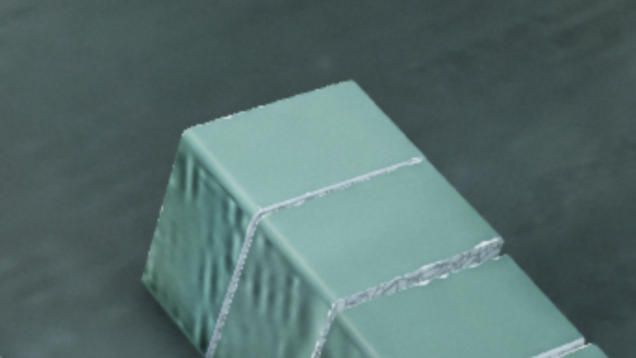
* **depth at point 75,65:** 0.48 meters.
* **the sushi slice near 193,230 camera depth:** 0.42 meters.
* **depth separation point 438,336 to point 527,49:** 0.13 meters.
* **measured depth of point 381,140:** 0.42 meters.
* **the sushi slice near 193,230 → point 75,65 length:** 0.07 meters.
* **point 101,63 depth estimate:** 0.48 meters.
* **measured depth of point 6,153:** 0.45 meters.
